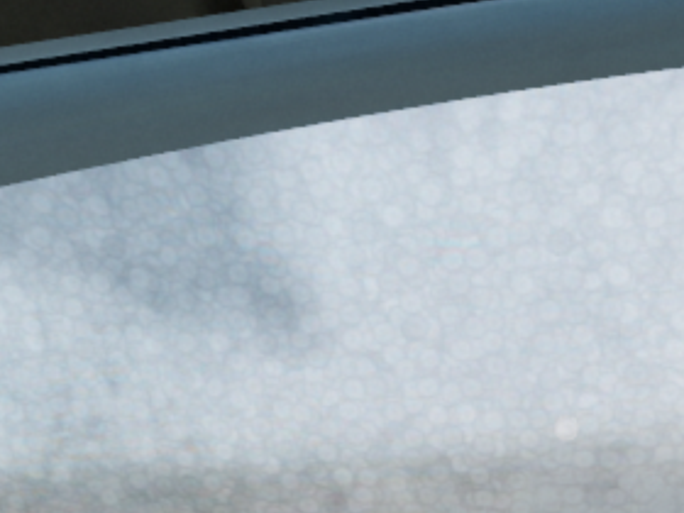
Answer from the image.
What distance separates the point at [128, 245] from the camera?
Answer: 262 mm
What's the straight distance from the point at [291, 431] over to the point at [245, 462]?
Answer: 21 mm
From this vantage point, how far off is the point at [245, 462]?
Answer: 268 mm
